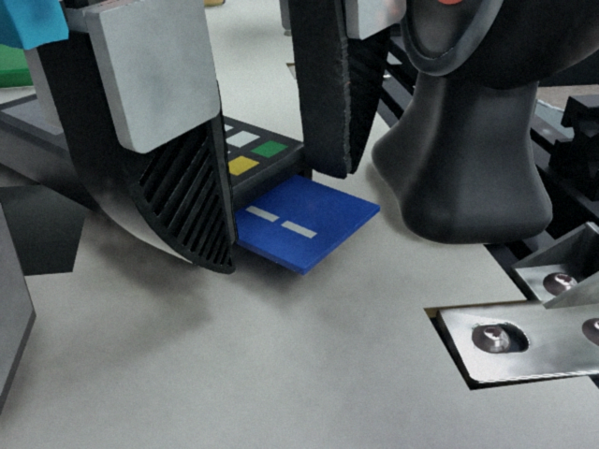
pixel (303, 438) camera distance:
16 centimeters
pixel (140, 159) camera depth:
15 centimeters
more remote of pixel (317, 301) and pixel (183, 169):
pixel (317, 301)
more distant: pixel (430, 148) or pixel (146, 342):
pixel (430, 148)
camera-to-pixel (45, 376) distance:
17 centimeters
pixel (45, 376) to pixel (317, 301) straight line:
9 centimeters
